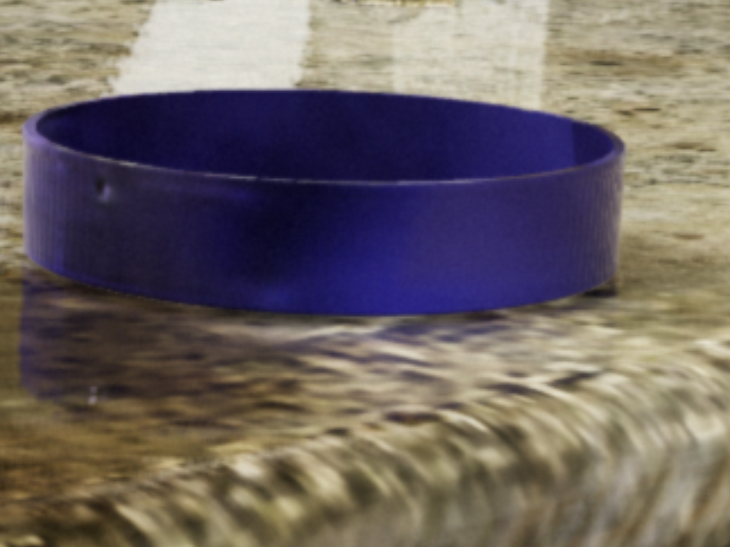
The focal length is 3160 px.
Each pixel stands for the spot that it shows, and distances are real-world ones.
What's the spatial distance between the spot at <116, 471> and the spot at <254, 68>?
0.422 metres
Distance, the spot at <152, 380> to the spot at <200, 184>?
0.058 metres
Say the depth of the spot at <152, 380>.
0.499 metres
